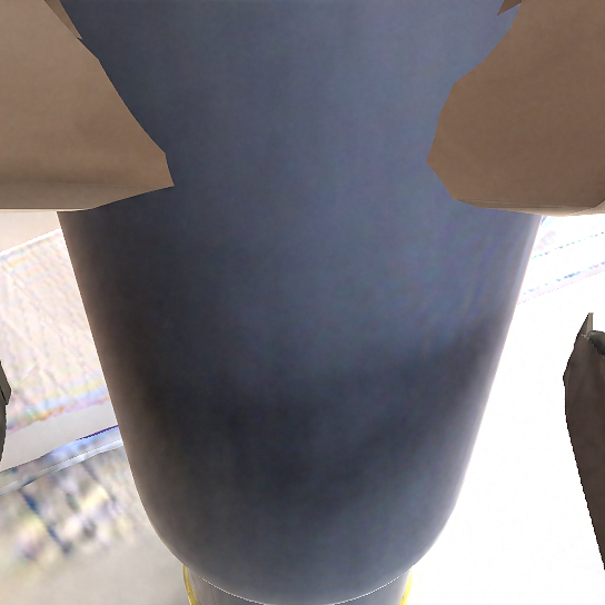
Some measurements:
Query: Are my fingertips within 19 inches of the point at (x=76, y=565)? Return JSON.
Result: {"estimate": true}
